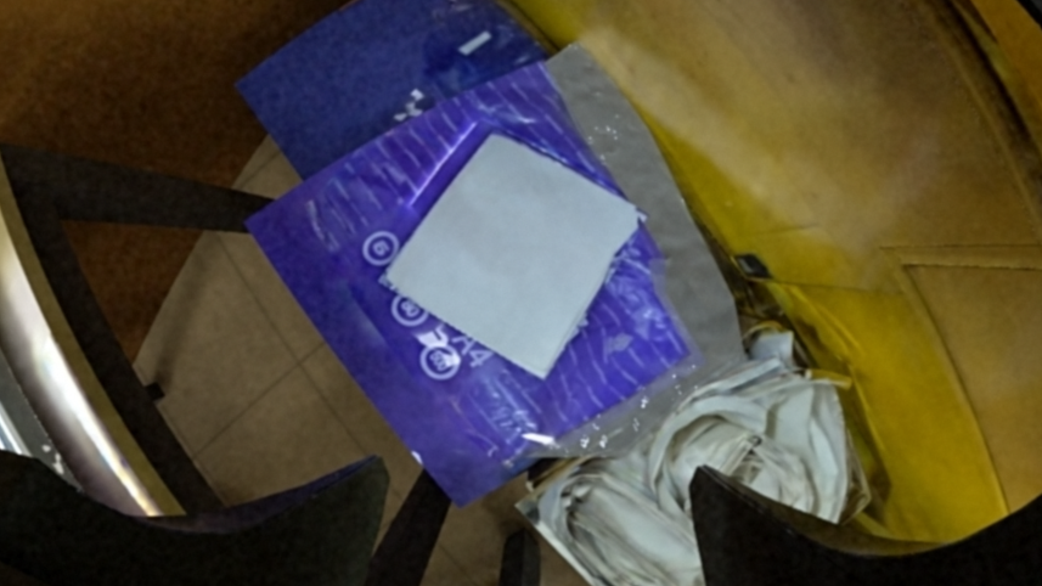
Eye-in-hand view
* **the pale grey paper sheet at (502, 253) width estimate:** 19 cm
* **the pale grey paper sheet at (502, 253) depth estimate:** 54 cm
